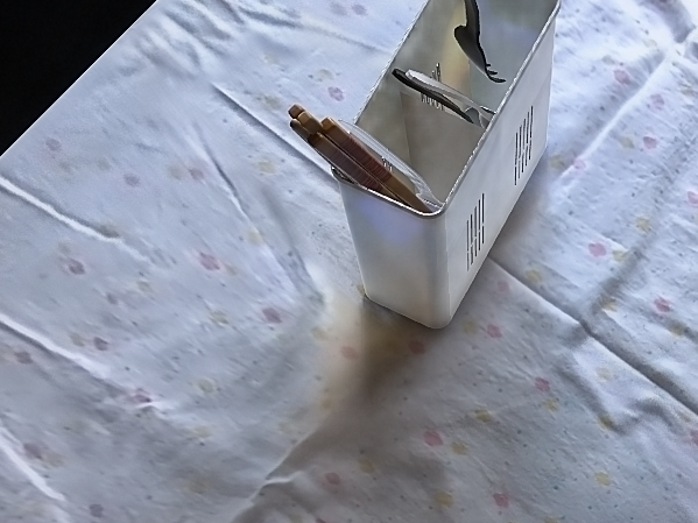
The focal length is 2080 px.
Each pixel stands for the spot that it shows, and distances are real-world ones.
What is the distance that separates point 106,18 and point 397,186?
111.8cm

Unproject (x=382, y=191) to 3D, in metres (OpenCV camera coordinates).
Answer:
(0.018, -0.036, 1.085)

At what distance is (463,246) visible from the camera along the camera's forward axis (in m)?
1.14

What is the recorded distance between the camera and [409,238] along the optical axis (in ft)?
3.58

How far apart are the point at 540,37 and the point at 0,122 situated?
1130mm

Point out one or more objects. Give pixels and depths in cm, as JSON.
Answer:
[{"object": "red banded wooden chopstick", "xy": [359, 155], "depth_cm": 104.2}, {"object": "black plastic fork", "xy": [467, 46], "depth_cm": 110.1}]

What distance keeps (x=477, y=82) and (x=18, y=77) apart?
1.00 meters

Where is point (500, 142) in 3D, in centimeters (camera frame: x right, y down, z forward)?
(8.1, -6.4, 111.2)

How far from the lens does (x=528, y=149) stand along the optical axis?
3.913 ft

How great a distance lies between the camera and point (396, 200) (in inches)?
43.53

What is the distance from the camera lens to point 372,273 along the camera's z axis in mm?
1167

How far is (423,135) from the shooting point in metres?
1.16

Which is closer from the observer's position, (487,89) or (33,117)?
(487,89)

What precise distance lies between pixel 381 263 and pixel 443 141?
7.6 cm

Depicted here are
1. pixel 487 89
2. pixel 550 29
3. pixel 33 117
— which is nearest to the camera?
pixel 550 29

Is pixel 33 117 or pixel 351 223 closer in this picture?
pixel 351 223

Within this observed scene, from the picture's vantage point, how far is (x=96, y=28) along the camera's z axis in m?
2.16

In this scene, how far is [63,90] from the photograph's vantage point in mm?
2131
